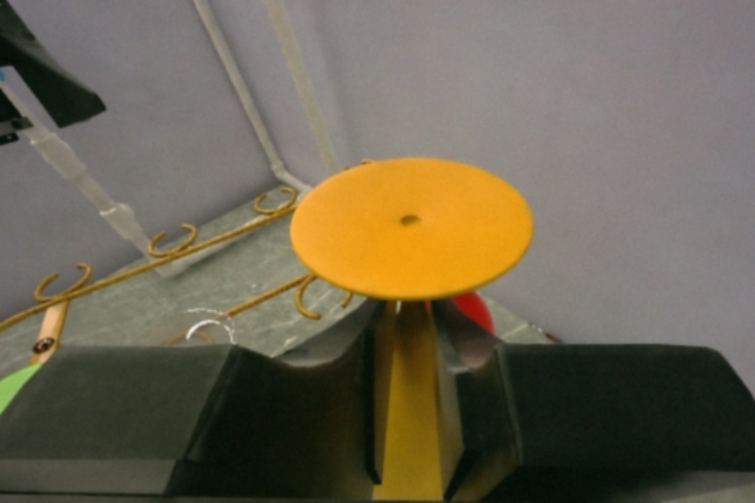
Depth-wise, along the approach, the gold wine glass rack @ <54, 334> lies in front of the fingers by 0.6 cm.
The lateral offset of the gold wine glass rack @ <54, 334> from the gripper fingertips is 21.2 cm left.
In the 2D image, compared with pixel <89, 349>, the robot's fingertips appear higher.
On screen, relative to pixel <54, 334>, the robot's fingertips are higher.
